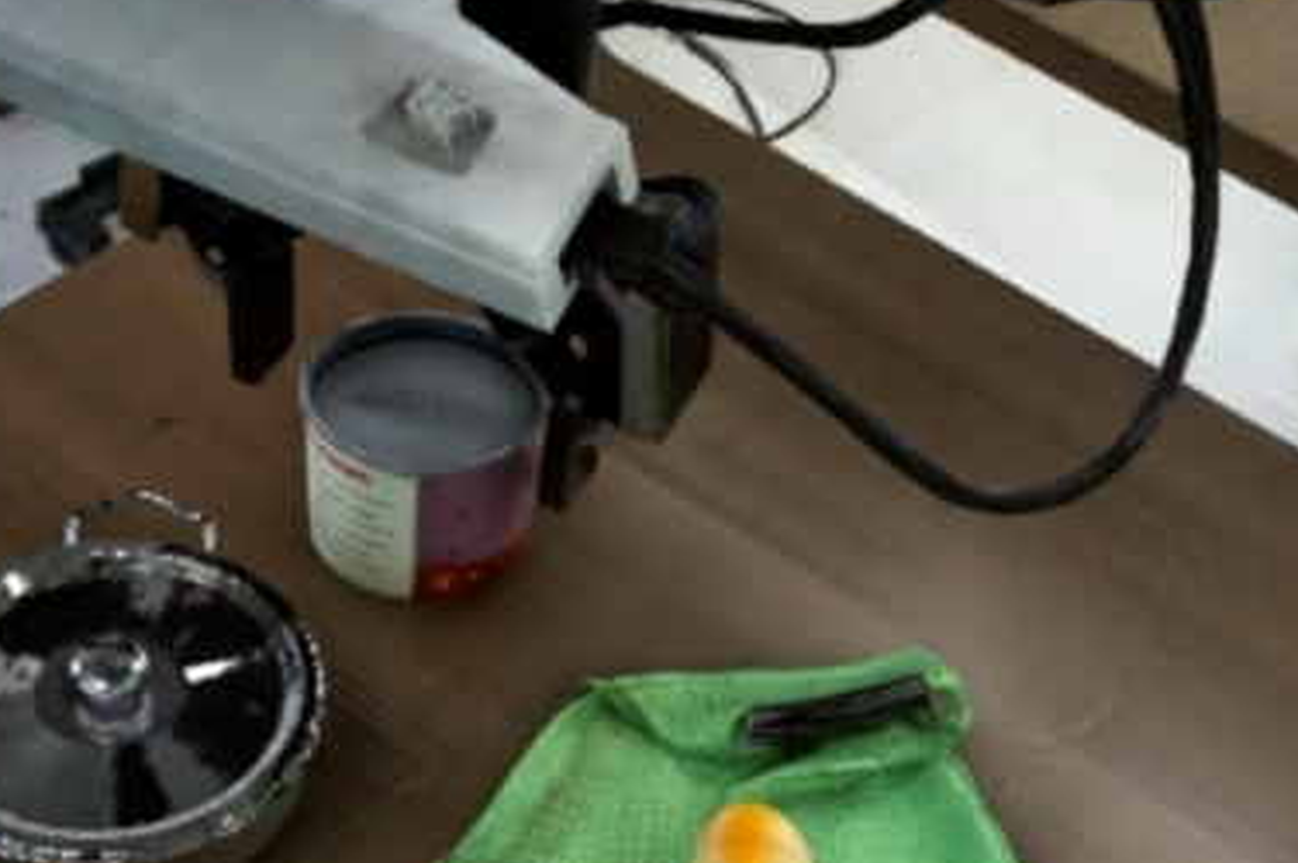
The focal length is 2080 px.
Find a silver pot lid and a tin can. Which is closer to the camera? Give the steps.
Silver pot lid: pixel (32, 733), depth ≈ 48.8 cm
Tin can: pixel (419, 481), depth ≈ 54.2 cm
Compare the depths: 48.8 < 54.2
Closer: silver pot lid
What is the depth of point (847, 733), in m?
0.56
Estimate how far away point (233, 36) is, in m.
0.38
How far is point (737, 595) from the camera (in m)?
0.60
